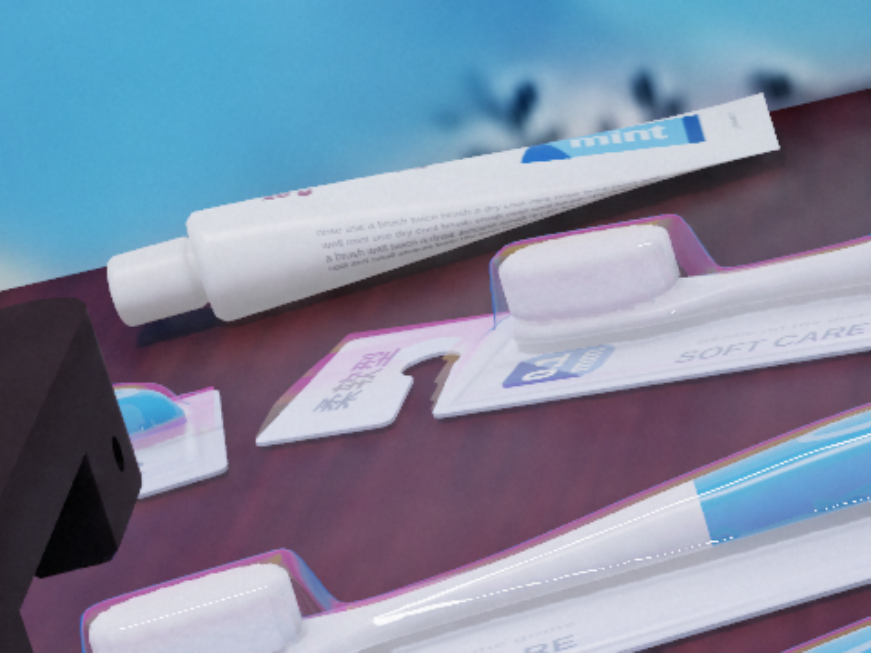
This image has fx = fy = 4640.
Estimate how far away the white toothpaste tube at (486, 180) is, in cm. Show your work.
True size ≈ 9.6 cm
Edges: (199, 270), (763, 94)
Apparent size = √((763 − 199)² + (270 − 94)²) = 591 px
Distance from the camera = focal length × true size ÷ apparent size = 4640 × 9.6 ÷ 591 = 75.4 cm
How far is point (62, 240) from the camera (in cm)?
79.7
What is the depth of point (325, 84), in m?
0.78
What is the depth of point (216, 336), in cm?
72.8
